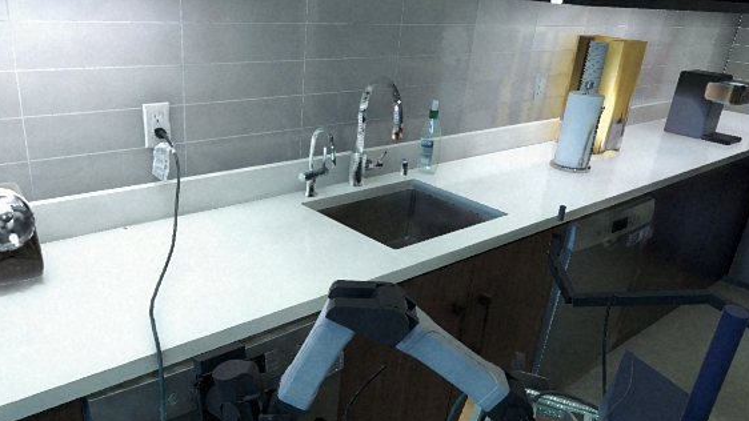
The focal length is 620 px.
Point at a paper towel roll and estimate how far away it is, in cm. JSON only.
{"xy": [577, 120], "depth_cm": 239.8}
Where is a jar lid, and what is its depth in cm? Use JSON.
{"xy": [16, 223], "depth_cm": 127.0}
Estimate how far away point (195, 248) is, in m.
1.565
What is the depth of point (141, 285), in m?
1.368
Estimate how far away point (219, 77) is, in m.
1.703
